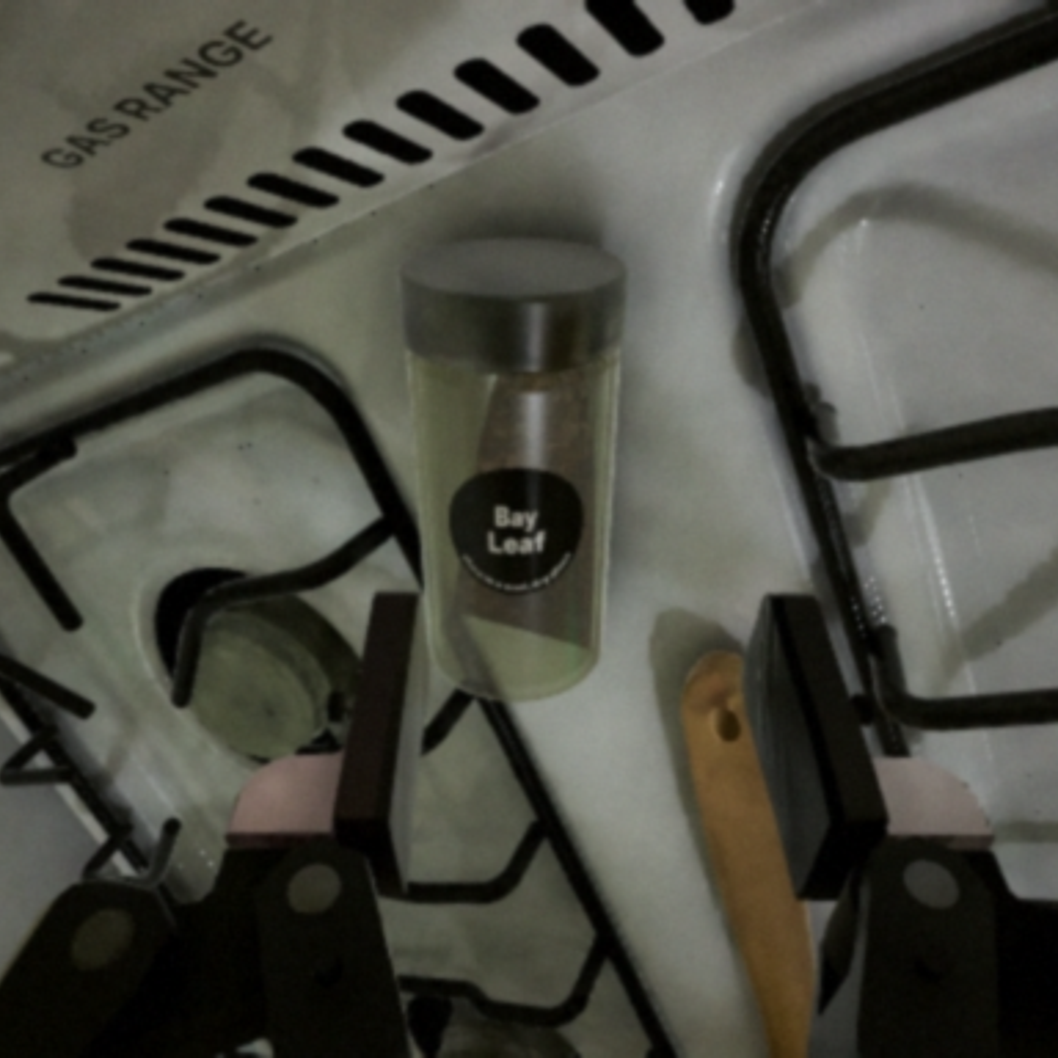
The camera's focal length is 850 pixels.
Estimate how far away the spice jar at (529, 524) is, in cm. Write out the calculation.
True span ≈ 4.0 cm
Endpoints: (419, 526), (608, 524)
Span in the image = sqrt((608 - 419)^2 + (526 - 524)^2) = 189 px
Distance from the camera = focal length * true span / span in the image = 850 * 4.0 / 189 = 18.0 cm
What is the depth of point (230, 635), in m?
0.294
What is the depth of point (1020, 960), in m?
0.087
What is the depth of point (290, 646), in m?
0.300
